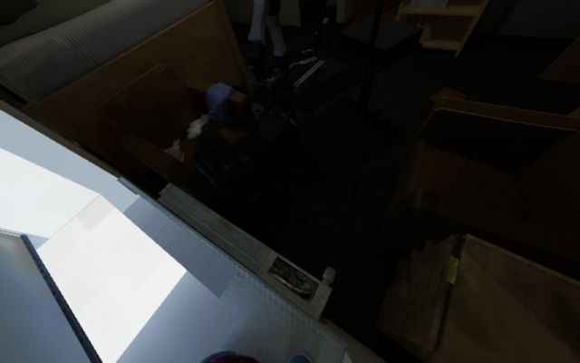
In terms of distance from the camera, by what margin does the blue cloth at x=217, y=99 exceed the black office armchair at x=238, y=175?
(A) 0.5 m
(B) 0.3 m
A
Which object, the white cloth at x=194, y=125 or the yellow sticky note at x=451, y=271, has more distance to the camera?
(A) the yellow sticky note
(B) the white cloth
B
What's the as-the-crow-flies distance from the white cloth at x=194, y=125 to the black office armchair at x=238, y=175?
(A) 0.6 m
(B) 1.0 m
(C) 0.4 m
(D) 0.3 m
B
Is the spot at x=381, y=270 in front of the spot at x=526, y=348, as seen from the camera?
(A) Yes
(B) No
B
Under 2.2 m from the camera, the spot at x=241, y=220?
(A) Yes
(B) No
A
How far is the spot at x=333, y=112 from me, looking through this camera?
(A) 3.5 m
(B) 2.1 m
B
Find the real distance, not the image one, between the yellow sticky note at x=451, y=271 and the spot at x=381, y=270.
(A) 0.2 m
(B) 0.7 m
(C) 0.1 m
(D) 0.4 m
B
